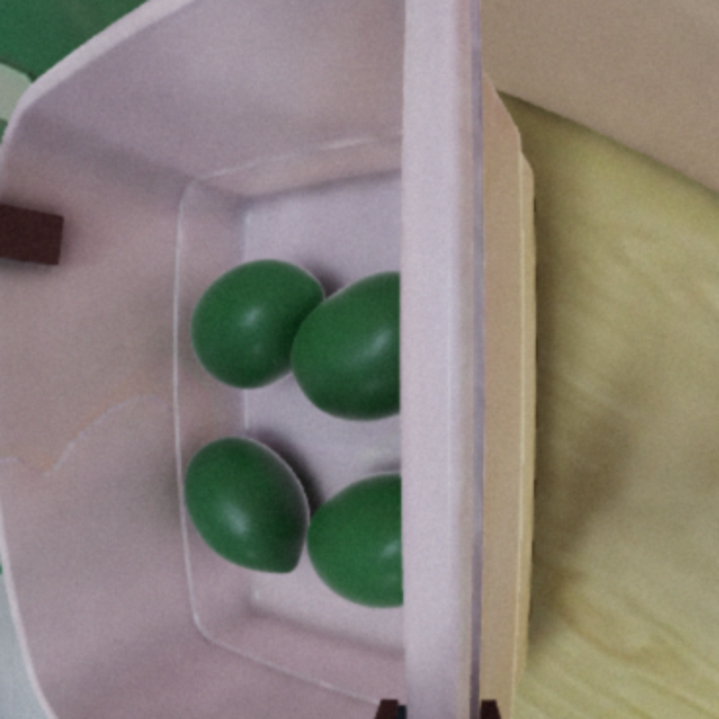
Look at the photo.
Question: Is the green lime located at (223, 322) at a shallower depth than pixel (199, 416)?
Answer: Yes.

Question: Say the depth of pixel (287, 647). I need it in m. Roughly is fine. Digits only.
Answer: 0.26

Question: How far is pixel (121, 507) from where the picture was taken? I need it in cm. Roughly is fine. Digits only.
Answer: 25

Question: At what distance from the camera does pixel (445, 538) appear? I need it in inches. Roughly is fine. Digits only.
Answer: 4

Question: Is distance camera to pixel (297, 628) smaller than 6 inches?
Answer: No.

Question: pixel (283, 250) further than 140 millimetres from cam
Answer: Yes.

